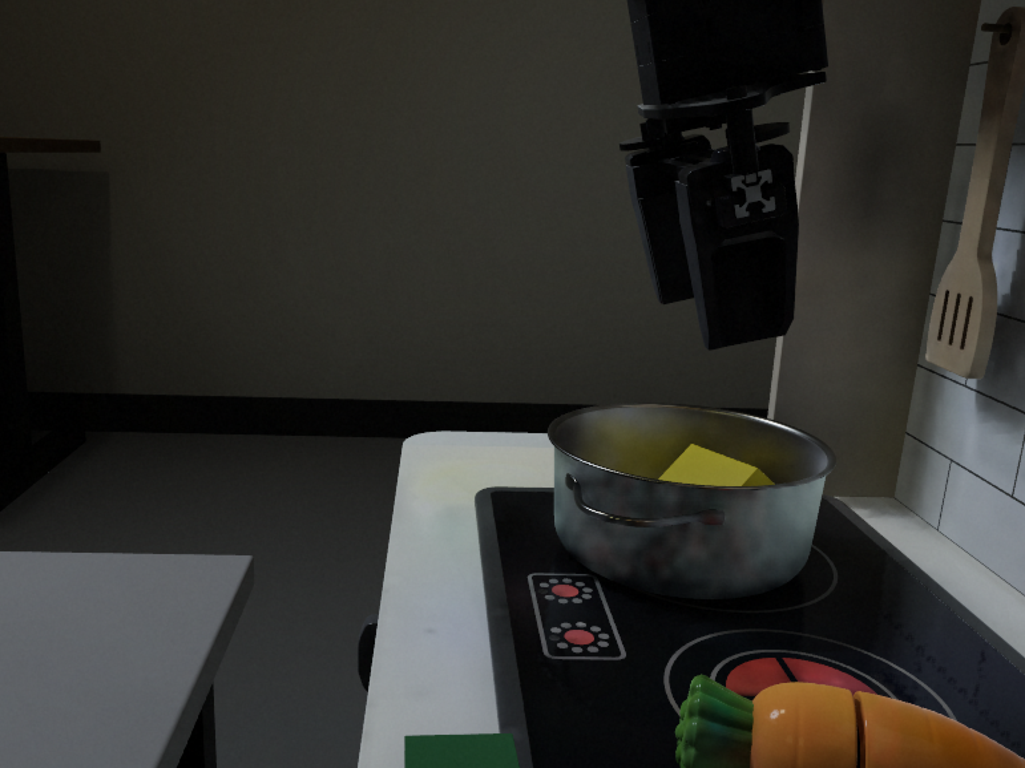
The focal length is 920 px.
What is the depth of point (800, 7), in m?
0.243
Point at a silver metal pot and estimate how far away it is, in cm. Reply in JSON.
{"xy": [652, 553], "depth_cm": 35.8}
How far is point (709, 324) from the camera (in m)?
0.243
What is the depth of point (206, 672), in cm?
53.7
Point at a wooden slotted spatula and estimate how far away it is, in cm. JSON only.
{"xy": [965, 348], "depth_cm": 40.0}
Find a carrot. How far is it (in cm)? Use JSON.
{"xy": [806, 762], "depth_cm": 22.6}
